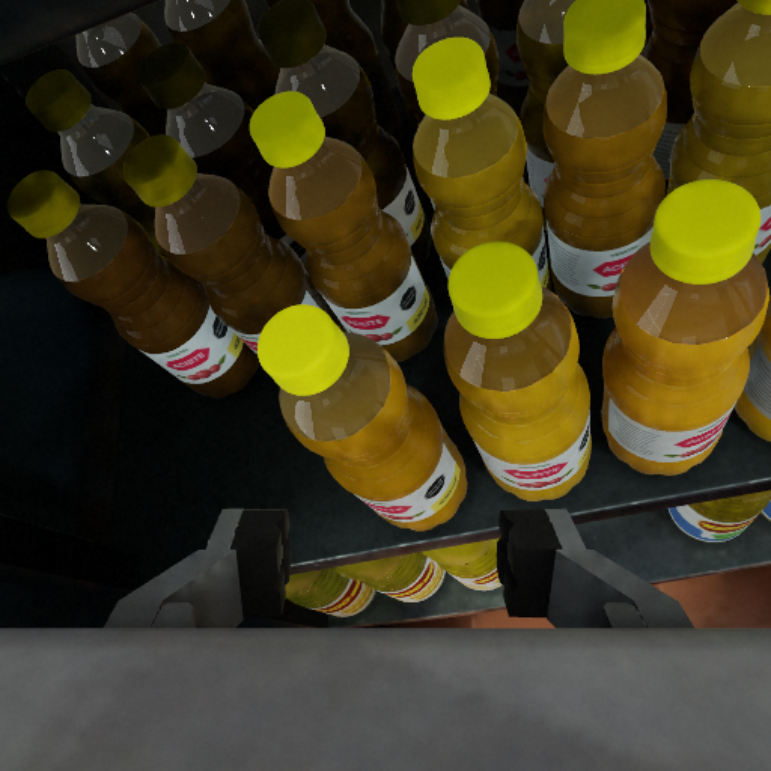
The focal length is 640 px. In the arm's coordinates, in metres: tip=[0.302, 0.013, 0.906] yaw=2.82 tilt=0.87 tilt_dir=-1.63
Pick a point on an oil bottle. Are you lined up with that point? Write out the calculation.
Oil bottle: pixel (371, 276)
Spot straight below the gripper: (563, 660)
Error right in the image ≈ -0.052 m
Error up in the image ≈ 0.176 m
Image right, in the arm's axes = (cos(yaw), sin(yaw)) = (cos(2.82), sin(2.82)) = (-0.949, 0.316)
Image up, in the arm's axes = (-sin(yaw), cos(yaw)) = (-0.316, -0.949)
Move = error right · image right + error up · image up = -0.052 · (-0.949, 0.316) + 0.176 · (-0.316, -0.949) = (-0.006, -0.183) m
Target = tip + move = (0.302, 0.013) + (-0.006, -0.183) = (0.296, -0.170) m
Distance to move = √((-0.006)² + (-0.183)²) = 0.183 m
Lined up (within 0.02 m)? 0.183 ≥ 0.02, so no
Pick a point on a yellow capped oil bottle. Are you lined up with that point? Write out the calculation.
Yellow capped oil bottle: pixel (520, 378)
Spot straight below the gripper: (563, 660)
Error right in the image ≈ 0.028 m (measured in the arm's xy plane; from this camera angle, the point appears left of the landing spot)
Error up in the image ≈ 0.072 m
Image right, in the arm's axes = (cos(yaw), sin(yaw)) = (cos(2.82), sin(2.82)) = (-0.949, 0.316)
Image up, in the arm's axes = (-sin(yaw), cos(yaw)) = (-0.316, -0.949)
Move = error right · image right + error up · image up = 0.028 · (-0.949, 0.316) + 0.072 · (-0.316, -0.949) = (-0.049, -0.059) m
Target = tip + move = (0.302, 0.013) + (-0.049, -0.059) = (0.253, -0.046) m
Distance to move = √((-0.049)² + (-0.059)²) = 0.077 m
Lined up (within 0.02 m)? 0.077 ≥ 0.02, so no
